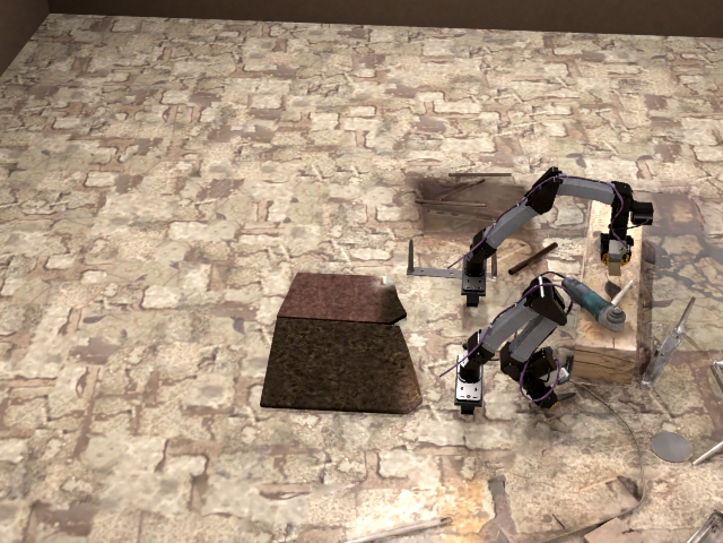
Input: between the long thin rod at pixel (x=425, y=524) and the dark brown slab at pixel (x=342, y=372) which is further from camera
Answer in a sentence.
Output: In terms of distance to the camera, between the long thin rod at pixel (x=425, y=524) and the dark brown slab at pixel (x=342, y=372) the larger belongs to the dark brown slab.
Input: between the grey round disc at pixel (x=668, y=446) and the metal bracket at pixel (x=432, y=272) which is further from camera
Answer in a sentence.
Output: In terms of distance to the camera, between the grey round disc at pixel (x=668, y=446) and the metal bracket at pixel (x=432, y=272) the larger belongs to the metal bracket.
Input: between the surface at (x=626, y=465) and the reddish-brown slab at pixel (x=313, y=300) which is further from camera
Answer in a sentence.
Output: In terms of distance to the camera, between the surface at (x=626, y=465) and the reddish-brown slab at pixel (x=313, y=300) the larger belongs to the reddish-brown slab at pixel (x=313, y=300).
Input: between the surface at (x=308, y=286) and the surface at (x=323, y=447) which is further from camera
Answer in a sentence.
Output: In terms of distance to the camera, between the surface at (x=308, y=286) and the surface at (x=323, y=447) the larger belongs to the surface at (x=308, y=286).
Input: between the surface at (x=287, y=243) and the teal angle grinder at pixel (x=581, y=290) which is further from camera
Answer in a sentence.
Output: In terms of distance to the camera, between the surface at (x=287, y=243) and the teal angle grinder at pixel (x=581, y=290) the larger belongs to the surface at (x=287, y=243).
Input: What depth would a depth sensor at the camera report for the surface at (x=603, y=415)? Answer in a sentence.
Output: The camera sees the surface at (x=603, y=415) at a depth of 344 cm.
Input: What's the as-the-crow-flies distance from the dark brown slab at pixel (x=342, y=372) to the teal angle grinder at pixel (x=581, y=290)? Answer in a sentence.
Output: The vector from the dark brown slab at pixel (x=342, y=372) to the teal angle grinder at pixel (x=581, y=290) has a length of 79 cm.
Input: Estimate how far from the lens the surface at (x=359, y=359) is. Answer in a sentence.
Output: The surface at (x=359, y=359) appears at a camera distance of 362 cm.
